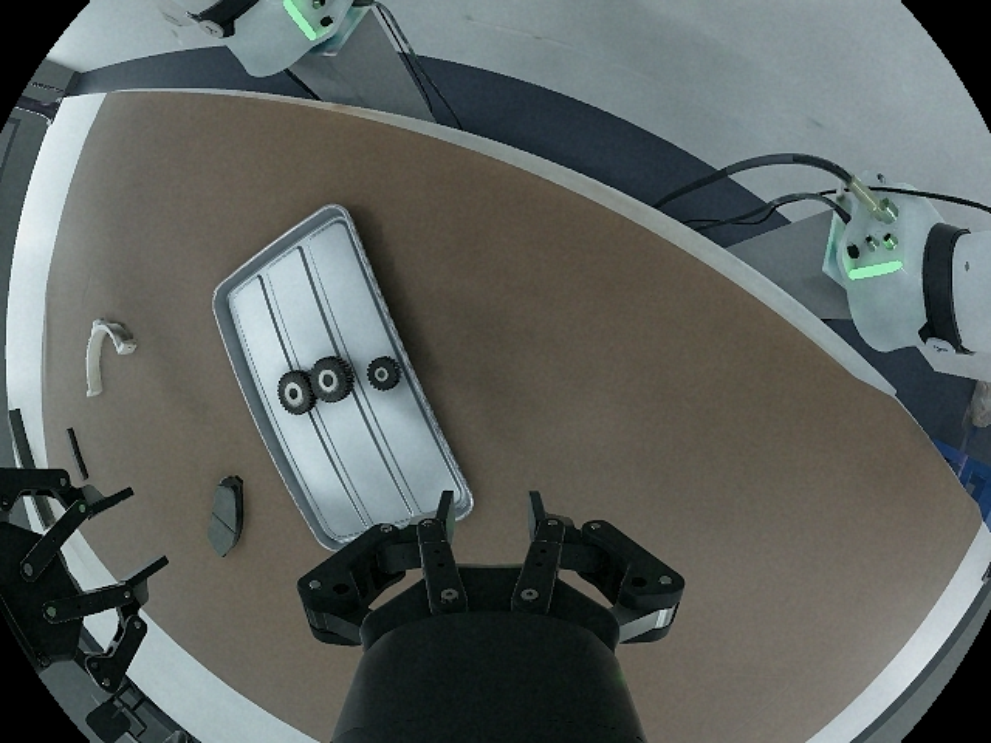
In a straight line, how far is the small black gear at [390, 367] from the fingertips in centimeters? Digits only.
10.6
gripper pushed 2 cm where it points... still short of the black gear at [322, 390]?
yes
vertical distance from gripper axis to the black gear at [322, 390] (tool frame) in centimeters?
up: 5.7
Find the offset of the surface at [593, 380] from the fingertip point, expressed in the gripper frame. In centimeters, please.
right: 6.5, up: 6.5 and forward: 4.0
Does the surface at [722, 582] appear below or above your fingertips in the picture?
below
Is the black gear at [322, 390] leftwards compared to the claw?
yes
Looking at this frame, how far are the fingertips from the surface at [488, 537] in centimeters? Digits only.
7.2
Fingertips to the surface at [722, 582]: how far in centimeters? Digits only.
22.4
